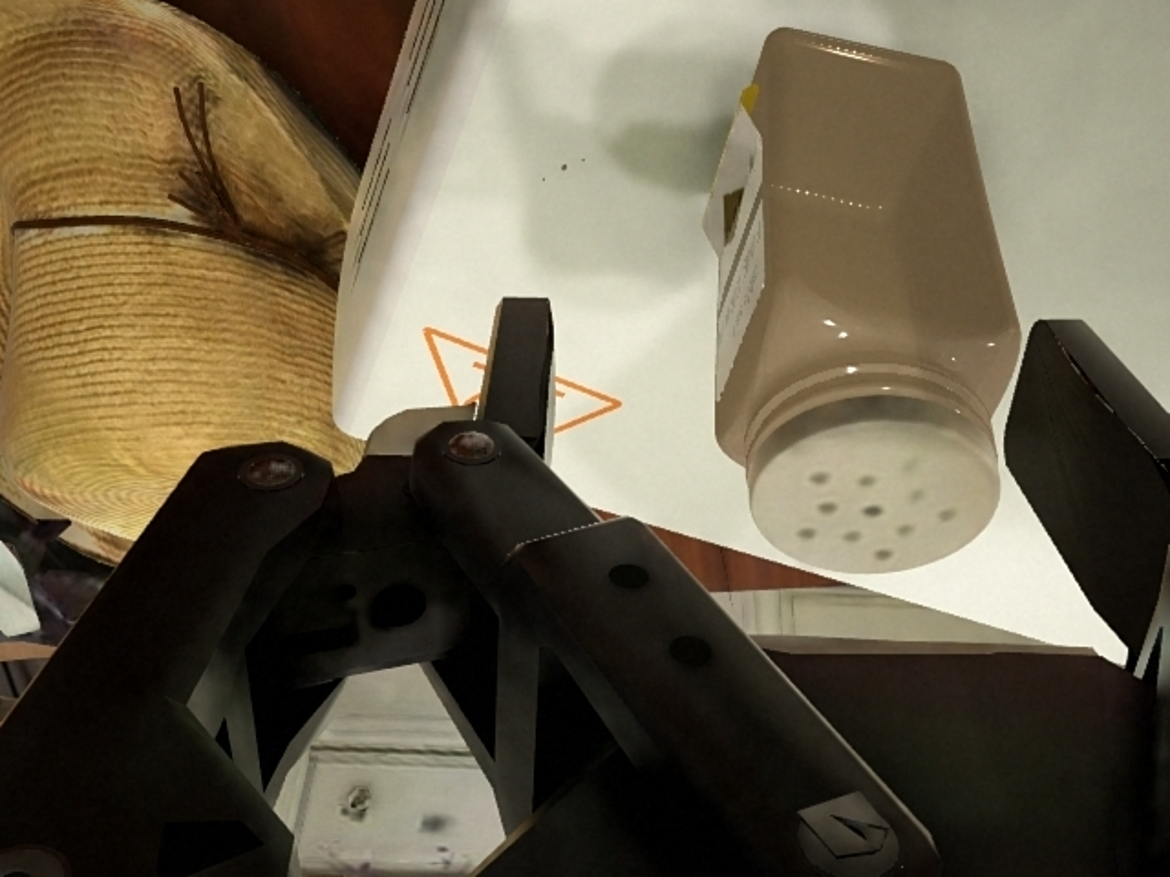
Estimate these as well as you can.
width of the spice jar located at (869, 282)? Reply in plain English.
To grasp the spice jar located at (869, 282), the gripper must open about 0.053 m.
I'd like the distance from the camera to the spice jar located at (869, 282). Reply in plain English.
The distance between the camera and the spice jar located at (869, 282) comes out to 0.195 m.
